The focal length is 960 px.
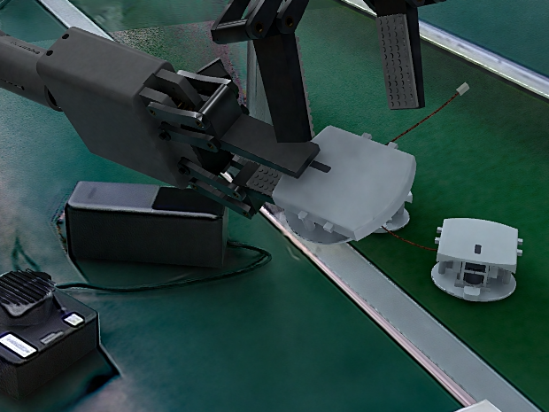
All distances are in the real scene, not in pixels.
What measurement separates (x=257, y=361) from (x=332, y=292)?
0.110 meters

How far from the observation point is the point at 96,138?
68.3cm

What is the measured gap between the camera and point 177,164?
63.6 cm

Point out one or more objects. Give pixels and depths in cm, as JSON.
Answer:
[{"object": "white plastic housing", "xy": [338, 175], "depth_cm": 55.0}, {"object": "black cable", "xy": [118, 290], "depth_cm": 73.3}]

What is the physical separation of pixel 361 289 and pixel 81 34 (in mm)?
289

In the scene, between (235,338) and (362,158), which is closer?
(362,158)

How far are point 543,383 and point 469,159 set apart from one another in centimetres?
37.1

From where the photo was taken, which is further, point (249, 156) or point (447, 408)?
point (447, 408)

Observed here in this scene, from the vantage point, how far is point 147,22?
4.549 feet

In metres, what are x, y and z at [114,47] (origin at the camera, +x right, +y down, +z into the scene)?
(-0.105, -0.104, 0.633)

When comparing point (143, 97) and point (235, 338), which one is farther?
point (235, 338)

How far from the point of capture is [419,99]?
0.557 meters

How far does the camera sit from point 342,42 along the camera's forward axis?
132.9 cm

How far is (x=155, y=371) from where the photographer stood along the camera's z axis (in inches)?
25.65

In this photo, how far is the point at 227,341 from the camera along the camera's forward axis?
0.688m

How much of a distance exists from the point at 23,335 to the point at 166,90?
0.188 metres

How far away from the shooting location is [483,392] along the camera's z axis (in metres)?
0.645

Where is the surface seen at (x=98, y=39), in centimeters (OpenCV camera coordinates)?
(-11.8, -11.2, 64.3)
